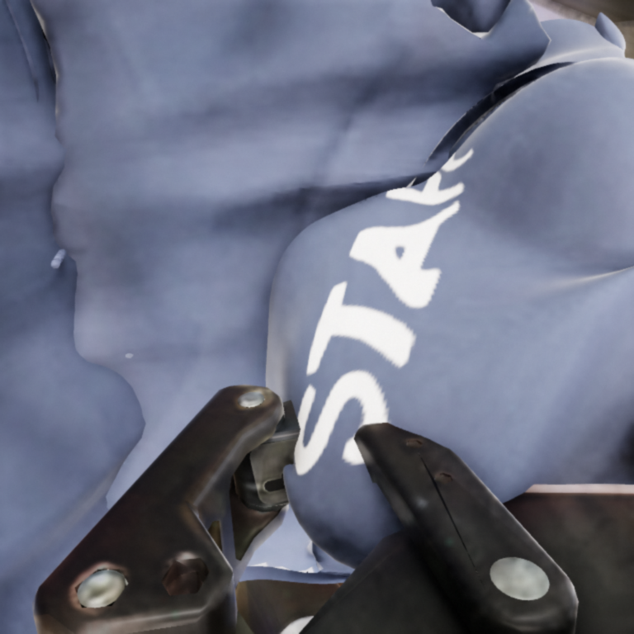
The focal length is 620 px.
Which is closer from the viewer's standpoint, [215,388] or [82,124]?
[82,124]

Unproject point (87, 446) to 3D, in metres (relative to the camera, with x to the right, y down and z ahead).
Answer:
(-0.062, 0.035, 0.168)

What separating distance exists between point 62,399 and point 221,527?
0.268ft

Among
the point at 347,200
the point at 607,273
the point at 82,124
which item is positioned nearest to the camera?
the point at 607,273

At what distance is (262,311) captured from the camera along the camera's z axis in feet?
0.575

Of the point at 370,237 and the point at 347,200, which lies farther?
the point at 347,200

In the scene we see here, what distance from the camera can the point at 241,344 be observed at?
0.579ft

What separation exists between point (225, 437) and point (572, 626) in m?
0.059

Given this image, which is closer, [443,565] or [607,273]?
[443,565]

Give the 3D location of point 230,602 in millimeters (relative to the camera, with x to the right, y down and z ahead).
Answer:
(-10, 35, 76)

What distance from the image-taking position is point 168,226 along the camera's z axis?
0.159 meters

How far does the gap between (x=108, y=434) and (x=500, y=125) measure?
5.07 inches

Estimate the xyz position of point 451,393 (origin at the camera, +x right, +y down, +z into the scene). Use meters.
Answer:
(0.021, 0.012, 0.096)

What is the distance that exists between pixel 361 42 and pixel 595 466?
108mm

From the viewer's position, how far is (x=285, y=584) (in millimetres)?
1322

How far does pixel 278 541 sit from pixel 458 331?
132mm

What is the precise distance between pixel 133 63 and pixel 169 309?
6.2 cm

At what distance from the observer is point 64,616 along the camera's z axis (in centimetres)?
7.1

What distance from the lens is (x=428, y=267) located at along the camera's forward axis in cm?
13.0

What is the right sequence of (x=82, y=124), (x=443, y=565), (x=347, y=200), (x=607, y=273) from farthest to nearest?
(x=347, y=200)
(x=82, y=124)
(x=607, y=273)
(x=443, y=565)

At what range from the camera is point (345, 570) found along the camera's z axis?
0.763 feet

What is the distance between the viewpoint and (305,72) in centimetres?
15.2

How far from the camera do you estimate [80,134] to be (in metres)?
0.147
